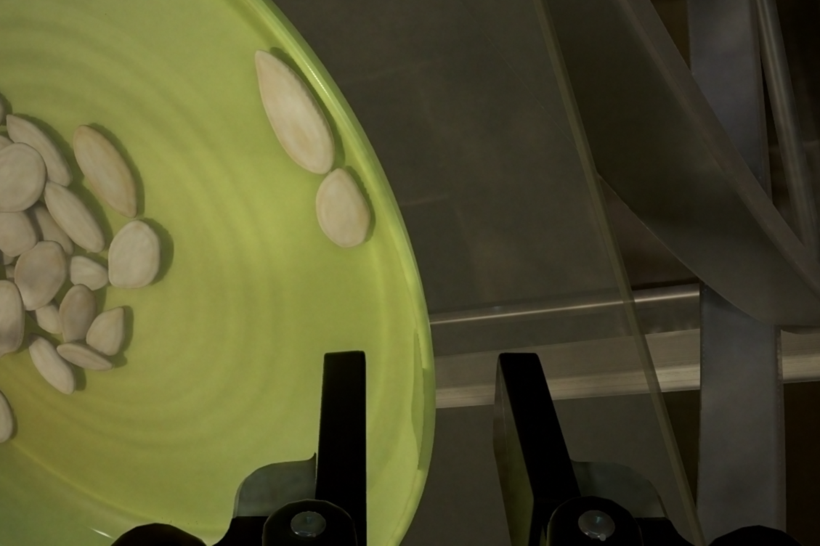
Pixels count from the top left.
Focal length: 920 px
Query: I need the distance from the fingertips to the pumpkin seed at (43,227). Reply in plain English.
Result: Close to 9.6 cm.
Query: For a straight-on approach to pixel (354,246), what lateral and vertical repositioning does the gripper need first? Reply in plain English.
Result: 1.4 cm left and 2.1 cm up in the gripper's frame.
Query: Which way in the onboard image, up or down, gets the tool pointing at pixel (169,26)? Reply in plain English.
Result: Needs to go up.
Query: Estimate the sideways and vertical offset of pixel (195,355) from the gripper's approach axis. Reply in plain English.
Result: The sideways and vertical offset from the gripper's axis to pixel (195,355) is 5.0 cm left and 1.7 cm down.
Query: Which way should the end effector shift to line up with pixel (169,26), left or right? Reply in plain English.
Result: My answer: left.
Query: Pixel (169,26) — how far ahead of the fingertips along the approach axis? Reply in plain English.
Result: 3.4 cm along the approach axis.
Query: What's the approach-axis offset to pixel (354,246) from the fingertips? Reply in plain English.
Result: That'd be 1.7 cm.
